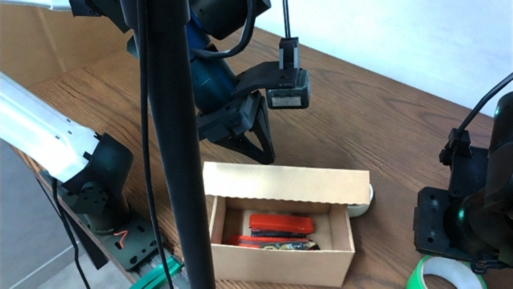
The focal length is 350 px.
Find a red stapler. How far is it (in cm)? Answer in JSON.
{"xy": [286, 227], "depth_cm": 54.5}
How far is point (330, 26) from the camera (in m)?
0.998
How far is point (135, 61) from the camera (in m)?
0.997
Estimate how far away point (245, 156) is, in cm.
71.2
